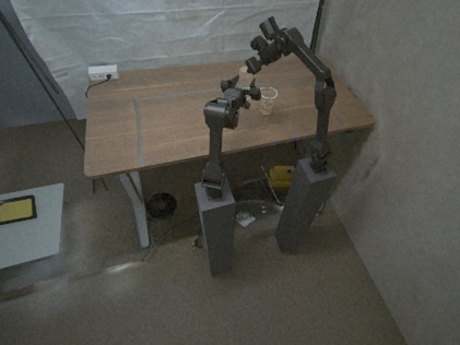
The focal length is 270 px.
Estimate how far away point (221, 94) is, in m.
1.543
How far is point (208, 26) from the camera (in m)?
1.538
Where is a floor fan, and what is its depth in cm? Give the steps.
Position in the image: (160, 210)
Endpoints: (161, 193), (161, 220)
Span in pixels = 220 - 193 = 27 px
Actual span ≈ 19.9 cm
Distance from the camera = focal length · actual span / span in pixels = 270 · 19.9 / 27 = 199.0 cm
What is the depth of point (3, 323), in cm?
149.6
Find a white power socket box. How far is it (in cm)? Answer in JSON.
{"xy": [96, 74], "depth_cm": 146.0}
